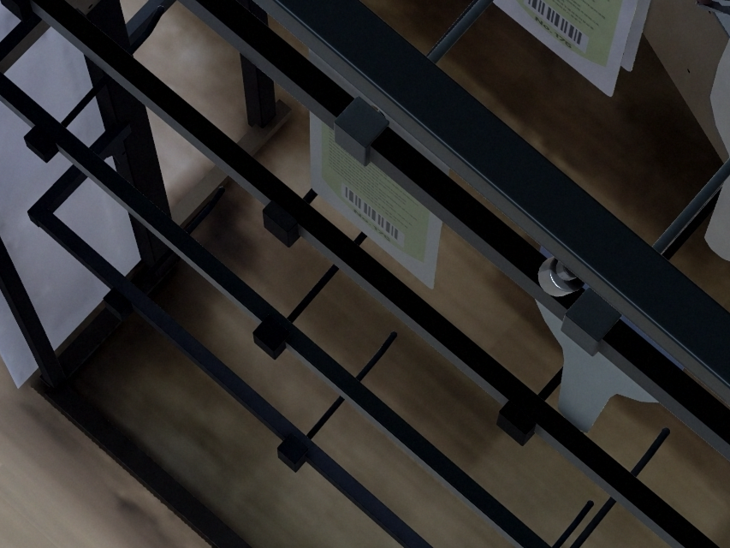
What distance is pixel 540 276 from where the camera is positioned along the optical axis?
876mm

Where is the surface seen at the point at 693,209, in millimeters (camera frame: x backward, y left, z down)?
(-1113, -144, -28)

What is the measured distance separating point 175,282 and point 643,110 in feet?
1.60

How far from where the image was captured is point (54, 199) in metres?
2.00

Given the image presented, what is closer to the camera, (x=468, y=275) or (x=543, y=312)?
(x=543, y=312)

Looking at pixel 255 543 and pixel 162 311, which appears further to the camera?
pixel 255 543

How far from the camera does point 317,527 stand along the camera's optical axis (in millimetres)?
2360

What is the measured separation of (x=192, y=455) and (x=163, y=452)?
28 mm

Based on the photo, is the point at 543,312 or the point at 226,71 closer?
the point at 543,312

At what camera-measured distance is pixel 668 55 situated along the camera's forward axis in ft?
7.35

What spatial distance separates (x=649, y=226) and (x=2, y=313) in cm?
64.6

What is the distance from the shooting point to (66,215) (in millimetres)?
2139

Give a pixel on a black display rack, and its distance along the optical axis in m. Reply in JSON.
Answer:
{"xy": [37, 101], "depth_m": 1.898}

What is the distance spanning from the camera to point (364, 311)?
2.42 metres

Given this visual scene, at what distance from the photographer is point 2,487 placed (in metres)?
2.37

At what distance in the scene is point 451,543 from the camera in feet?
7.73

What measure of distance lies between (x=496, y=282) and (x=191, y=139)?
1070 mm

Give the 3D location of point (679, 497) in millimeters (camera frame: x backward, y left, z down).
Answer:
(-2370, -294, 208)
